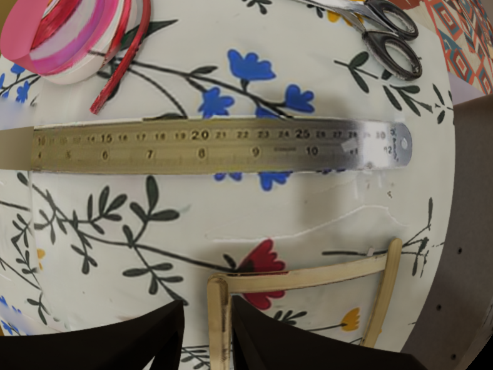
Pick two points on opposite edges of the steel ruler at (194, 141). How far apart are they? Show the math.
Real span ≈ 2.9 cm
Edge pixels: (194, 115), (194, 174)
Apparent span = 174 - 115 = 59 px
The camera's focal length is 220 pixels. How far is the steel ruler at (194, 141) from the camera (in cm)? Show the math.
Depth = focal length · real span / apparent span = 220 · 2.9 / 59 = 10.8 cm
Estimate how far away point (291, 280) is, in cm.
10.1
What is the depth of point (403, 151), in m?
0.107
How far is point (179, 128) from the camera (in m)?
0.108
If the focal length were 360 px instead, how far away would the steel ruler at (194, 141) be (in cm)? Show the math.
Depth = focal length · real span / apparent span = 360 · 2.9 / 59 = 17.7 cm
